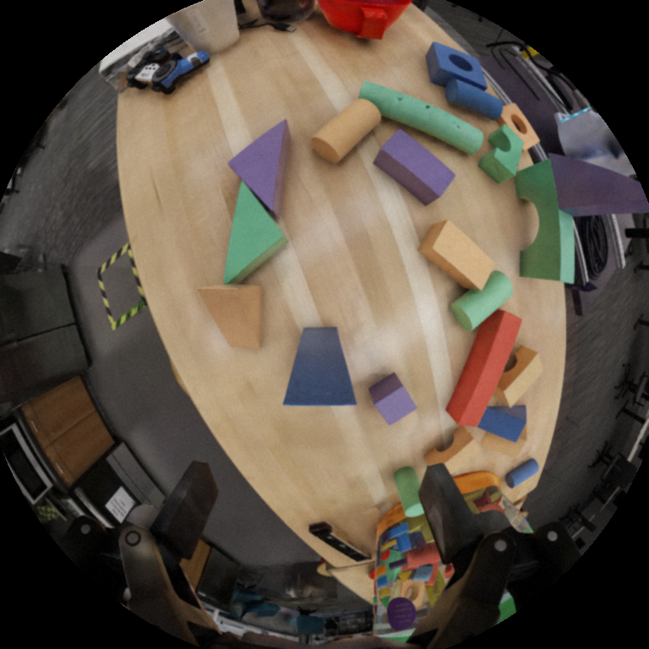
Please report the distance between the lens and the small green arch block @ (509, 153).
~17.4cm.
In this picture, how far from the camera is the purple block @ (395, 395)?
~23.5cm.
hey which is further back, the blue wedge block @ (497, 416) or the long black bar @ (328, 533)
The long black bar.
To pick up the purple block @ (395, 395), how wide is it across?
~3.7cm.
